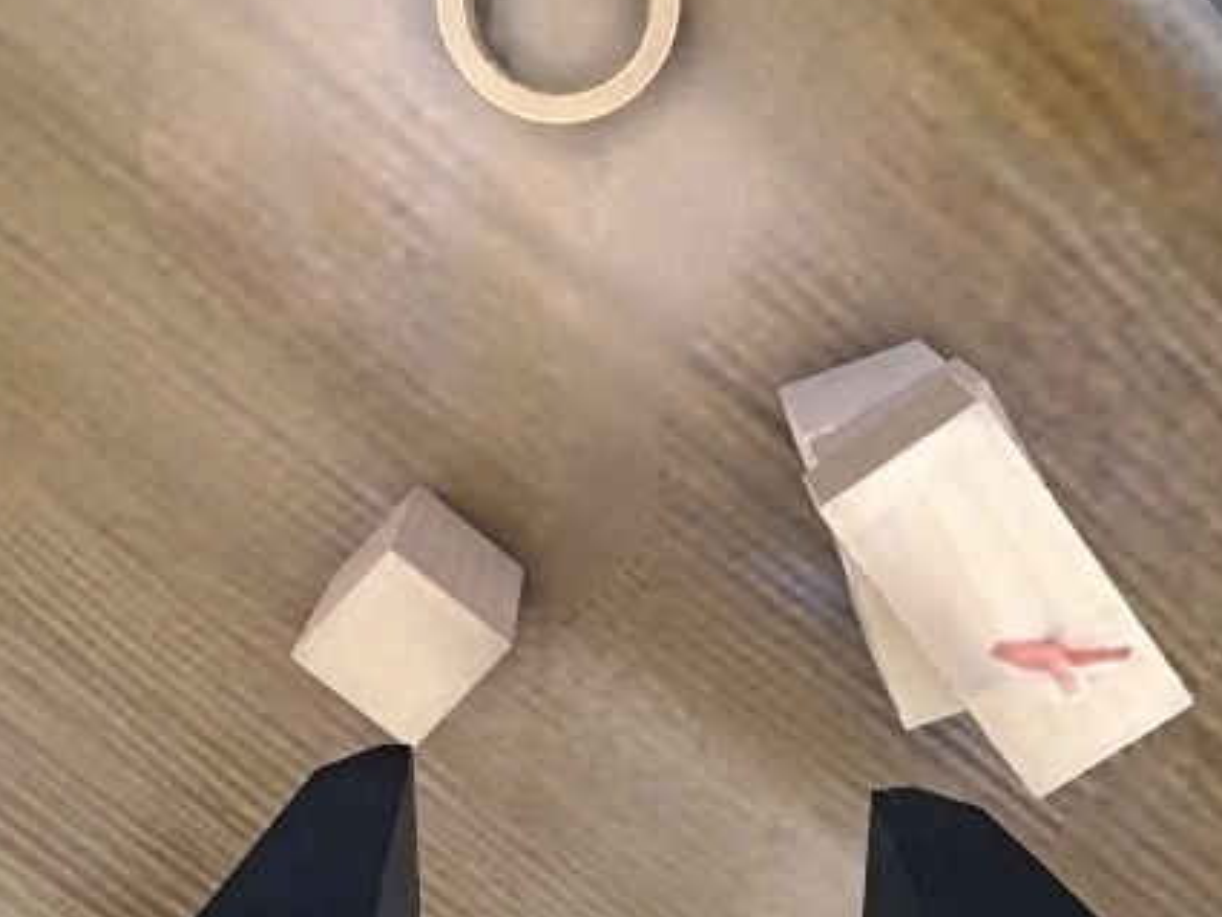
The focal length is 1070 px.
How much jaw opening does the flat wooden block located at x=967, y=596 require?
Looks like 2.8 centimetres.

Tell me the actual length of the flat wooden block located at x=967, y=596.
6.3 centimetres.

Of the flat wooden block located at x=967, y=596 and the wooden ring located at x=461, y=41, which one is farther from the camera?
The wooden ring is further away.

